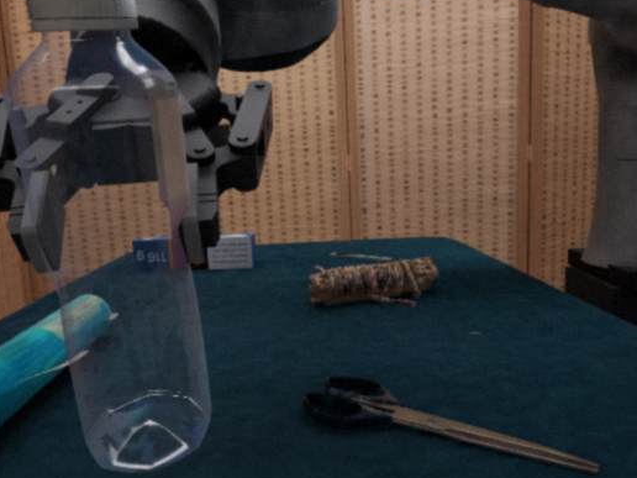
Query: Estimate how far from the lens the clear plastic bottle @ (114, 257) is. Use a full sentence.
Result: The clear plastic bottle @ (114, 257) appears at a camera distance of 165 mm.
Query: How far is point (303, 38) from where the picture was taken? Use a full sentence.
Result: From the viewpoint of this photo, point (303, 38) is 369 mm away.
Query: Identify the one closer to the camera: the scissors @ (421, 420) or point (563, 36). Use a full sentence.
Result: The scissors @ (421, 420) and point (563, 36) differ in depth, and the closer of them is the scissors @ (421, 420).
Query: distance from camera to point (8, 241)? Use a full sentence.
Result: Looking through the camera, point (8, 241) is about 1409 mm away.
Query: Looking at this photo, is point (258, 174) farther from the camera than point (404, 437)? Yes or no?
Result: No.
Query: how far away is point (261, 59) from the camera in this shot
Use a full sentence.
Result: Seen from the camera, point (261, 59) lies at a depth of 381 mm.
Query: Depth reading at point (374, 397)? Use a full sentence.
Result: The camera sees point (374, 397) at a depth of 363 mm.
